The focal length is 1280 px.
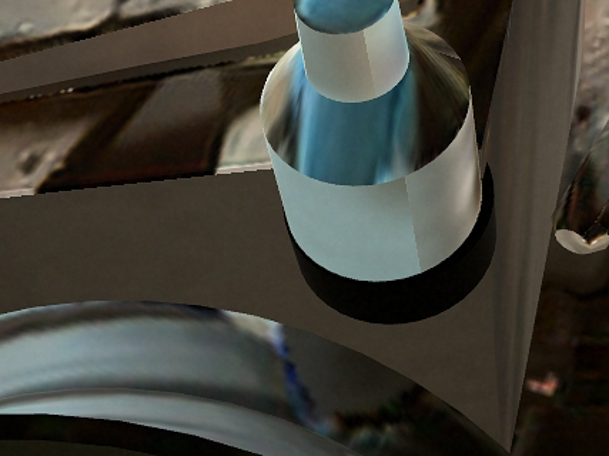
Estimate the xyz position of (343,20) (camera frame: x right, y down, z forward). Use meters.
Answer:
(0.008, -0.044, 0.268)

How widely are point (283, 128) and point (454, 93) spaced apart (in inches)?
1.58

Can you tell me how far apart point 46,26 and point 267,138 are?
0.085 metres

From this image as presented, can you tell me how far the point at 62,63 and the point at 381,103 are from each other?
0.108m

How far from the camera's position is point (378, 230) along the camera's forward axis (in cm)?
30.3

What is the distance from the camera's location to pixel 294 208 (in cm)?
31.3

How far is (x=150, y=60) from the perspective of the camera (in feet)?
1.164

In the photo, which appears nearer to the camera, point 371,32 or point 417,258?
point 371,32

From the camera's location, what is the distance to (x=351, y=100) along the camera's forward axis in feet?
0.929

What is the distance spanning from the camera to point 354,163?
0.942 feet

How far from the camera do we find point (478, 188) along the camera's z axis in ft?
1.061

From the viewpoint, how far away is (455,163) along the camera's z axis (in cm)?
29.8

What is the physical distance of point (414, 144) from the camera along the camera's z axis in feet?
0.942

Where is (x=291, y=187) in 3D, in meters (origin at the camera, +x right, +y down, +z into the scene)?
(-0.003, -0.010, 0.304)

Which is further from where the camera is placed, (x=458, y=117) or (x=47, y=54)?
(x=47, y=54)

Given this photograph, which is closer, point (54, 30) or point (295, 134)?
point (295, 134)

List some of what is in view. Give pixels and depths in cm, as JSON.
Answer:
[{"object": "small bottle", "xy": [391, 201], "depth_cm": 29.4}]

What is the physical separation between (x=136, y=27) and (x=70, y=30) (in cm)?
1.8
